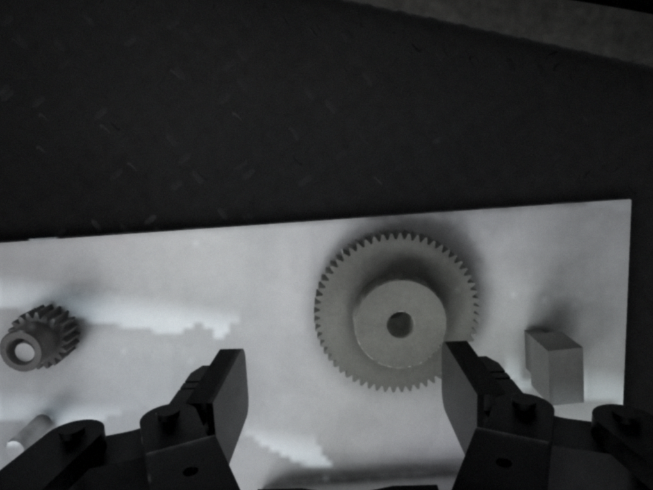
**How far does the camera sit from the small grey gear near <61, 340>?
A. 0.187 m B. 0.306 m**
A.

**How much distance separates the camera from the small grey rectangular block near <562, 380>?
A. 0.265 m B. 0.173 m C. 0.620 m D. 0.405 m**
B.

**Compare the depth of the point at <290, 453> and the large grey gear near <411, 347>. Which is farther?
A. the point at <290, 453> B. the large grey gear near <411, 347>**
A.

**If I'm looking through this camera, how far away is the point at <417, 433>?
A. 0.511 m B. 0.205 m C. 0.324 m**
B.

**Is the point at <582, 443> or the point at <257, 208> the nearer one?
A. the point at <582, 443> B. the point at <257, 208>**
A.

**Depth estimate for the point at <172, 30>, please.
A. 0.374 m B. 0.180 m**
B.

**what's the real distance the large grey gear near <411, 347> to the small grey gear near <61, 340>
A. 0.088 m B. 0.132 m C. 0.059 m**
B.

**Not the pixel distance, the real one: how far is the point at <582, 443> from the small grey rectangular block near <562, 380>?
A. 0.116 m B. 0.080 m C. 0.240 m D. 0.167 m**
B.

